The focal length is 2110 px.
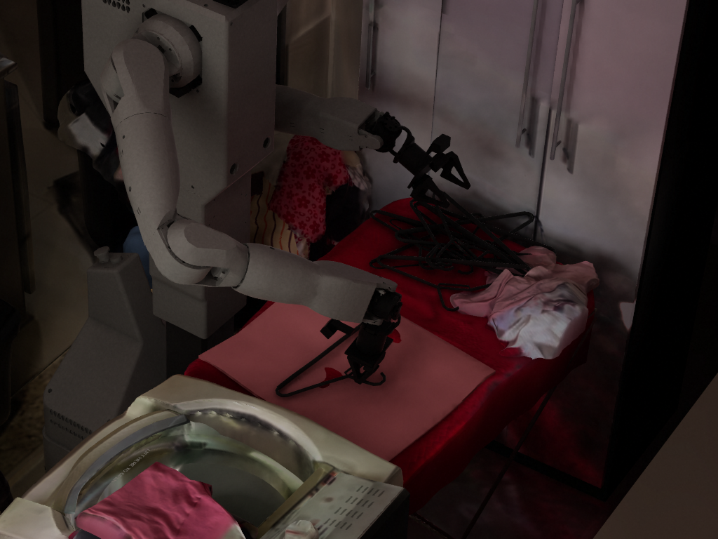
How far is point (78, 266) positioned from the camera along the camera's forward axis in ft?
19.47

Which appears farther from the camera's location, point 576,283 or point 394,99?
point 394,99

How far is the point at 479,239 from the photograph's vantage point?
4.80 m

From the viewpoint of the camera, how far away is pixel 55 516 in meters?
3.96

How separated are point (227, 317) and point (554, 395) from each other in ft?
2.92

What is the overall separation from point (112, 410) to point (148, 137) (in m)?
1.04

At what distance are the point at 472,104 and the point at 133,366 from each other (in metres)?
1.01

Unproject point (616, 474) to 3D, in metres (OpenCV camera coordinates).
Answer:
(0.653, 0.518, 5.342)

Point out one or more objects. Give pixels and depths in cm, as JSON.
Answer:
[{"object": "black hanger", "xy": [314, 360], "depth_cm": 442.8}, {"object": "crumpled garment", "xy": [552, 321], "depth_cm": 451.0}]

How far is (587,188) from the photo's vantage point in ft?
15.76

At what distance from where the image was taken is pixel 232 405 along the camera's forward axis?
4211 millimetres

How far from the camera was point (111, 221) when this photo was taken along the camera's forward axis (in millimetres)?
5864

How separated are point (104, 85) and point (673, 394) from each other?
1985 mm

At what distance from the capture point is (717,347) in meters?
5.85

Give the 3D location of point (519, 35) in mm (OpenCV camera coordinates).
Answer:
(357, -520, 4688)

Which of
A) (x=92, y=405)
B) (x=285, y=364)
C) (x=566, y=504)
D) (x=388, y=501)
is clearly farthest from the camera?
(x=566, y=504)

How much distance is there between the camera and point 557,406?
5226 mm

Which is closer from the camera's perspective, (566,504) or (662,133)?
(662,133)
